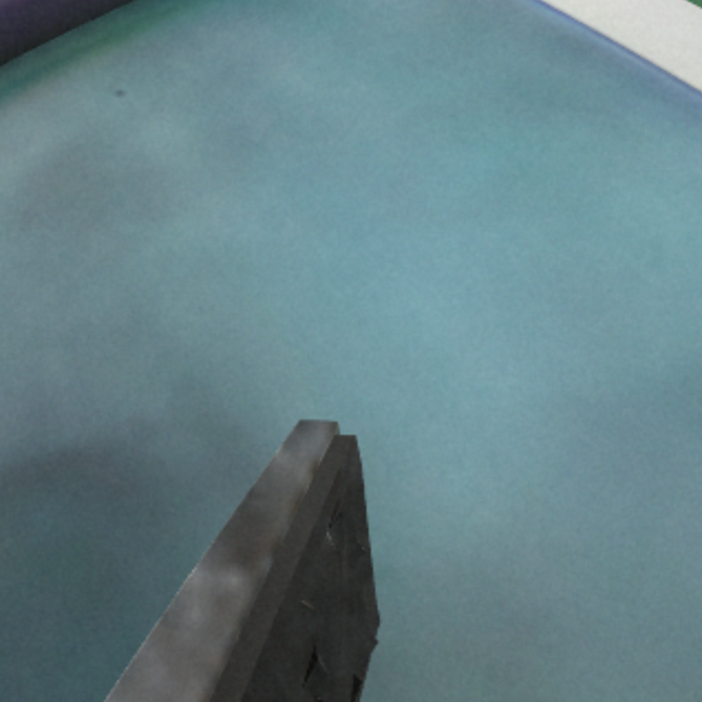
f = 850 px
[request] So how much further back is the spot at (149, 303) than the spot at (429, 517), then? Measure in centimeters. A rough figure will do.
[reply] 5
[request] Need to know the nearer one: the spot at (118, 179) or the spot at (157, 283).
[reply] spot at (157, 283)
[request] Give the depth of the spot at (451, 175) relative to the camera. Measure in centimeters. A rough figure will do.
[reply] 22
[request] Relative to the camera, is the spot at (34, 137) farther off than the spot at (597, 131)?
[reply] yes
